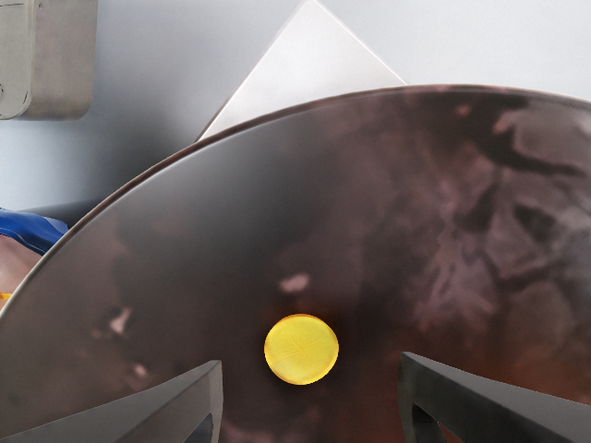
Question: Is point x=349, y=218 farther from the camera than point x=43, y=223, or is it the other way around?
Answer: point x=43, y=223

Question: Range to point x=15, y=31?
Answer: 60.5 cm

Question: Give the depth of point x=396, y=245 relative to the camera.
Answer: 14.0 cm

